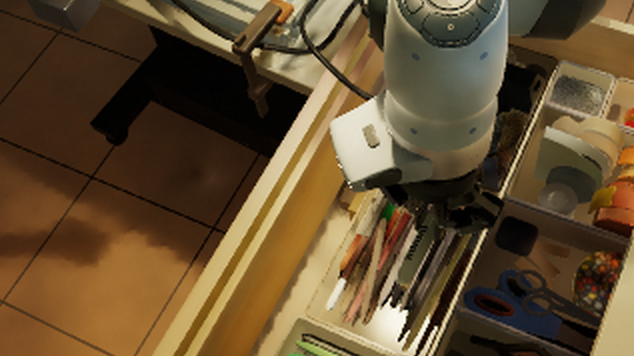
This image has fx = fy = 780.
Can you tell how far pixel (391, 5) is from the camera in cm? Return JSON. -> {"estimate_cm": 50.9}
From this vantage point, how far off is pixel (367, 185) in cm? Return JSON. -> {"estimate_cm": 61.6}
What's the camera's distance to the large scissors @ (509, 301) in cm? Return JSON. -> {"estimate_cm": 87.7}
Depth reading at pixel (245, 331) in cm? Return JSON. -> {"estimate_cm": 89.0}
